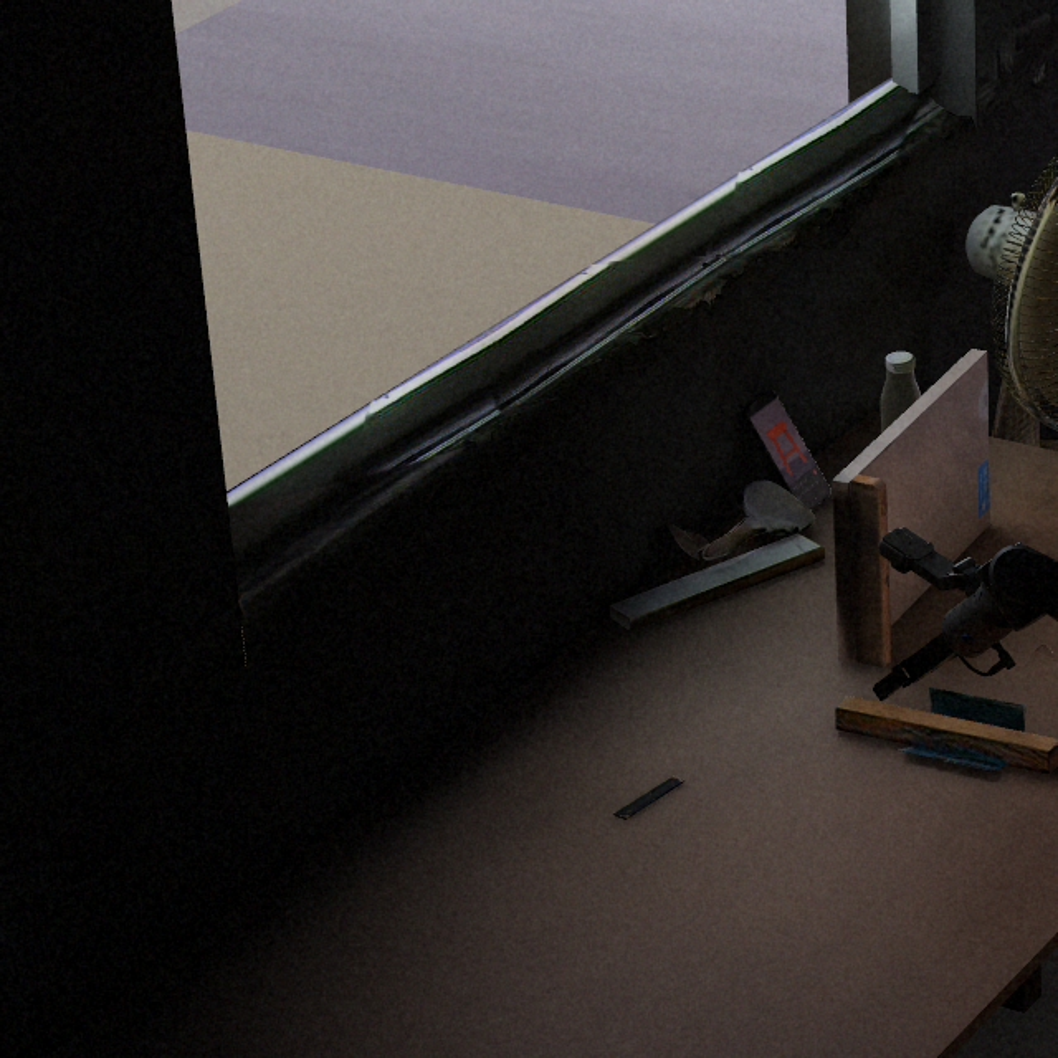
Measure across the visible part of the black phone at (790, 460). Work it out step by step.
Actual span ~ 15.5 cm
Endpoints: (756, 400), (816, 505)
Apparent span = sqrt((816 - 756)**2 + (505 - 400)**2) = 121 px
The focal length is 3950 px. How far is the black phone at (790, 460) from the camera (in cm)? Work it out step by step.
Distance from the camera = focal length * actual span / apparent span = 3950 * 15.5 / 121 = 506.0 cm
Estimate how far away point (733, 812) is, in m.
4.389
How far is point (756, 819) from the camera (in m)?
4.373
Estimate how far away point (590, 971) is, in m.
4.126
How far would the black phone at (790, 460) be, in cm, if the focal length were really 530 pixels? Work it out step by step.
Distance from the camera = focal length * actual span / apparent span = 530 * 15.5 / 121 = 67.9 cm
